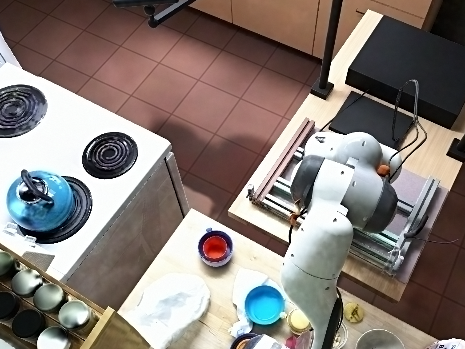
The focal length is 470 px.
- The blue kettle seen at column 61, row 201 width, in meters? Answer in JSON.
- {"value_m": 0.19}
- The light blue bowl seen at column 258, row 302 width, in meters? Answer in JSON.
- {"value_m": 0.11}
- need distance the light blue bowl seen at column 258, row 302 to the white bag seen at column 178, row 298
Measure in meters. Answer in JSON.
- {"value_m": 0.24}
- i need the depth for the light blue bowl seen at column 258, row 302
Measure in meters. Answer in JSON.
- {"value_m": 1.40}
